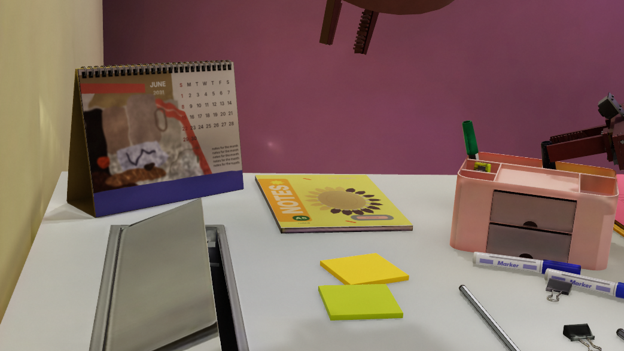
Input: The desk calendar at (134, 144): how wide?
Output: about 236 millimetres
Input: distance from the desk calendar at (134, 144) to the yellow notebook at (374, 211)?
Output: about 329 millimetres
